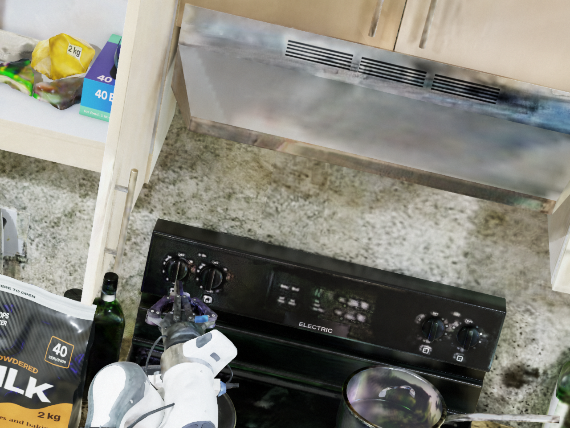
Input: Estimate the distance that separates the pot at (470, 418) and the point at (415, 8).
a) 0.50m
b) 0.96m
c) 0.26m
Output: b) 0.96m
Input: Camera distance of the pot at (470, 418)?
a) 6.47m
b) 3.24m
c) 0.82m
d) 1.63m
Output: b) 3.24m
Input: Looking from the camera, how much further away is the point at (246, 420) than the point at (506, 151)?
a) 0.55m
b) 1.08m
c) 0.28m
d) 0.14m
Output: a) 0.55m
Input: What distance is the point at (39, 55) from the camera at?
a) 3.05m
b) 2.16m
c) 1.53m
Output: a) 3.05m
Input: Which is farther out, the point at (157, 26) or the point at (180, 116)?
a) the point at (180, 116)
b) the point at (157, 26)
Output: a) the point at (180, 116)
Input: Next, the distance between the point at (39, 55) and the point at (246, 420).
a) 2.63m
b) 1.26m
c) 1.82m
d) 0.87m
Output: d) 0.87m
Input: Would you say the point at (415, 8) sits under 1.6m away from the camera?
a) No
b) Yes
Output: a) No
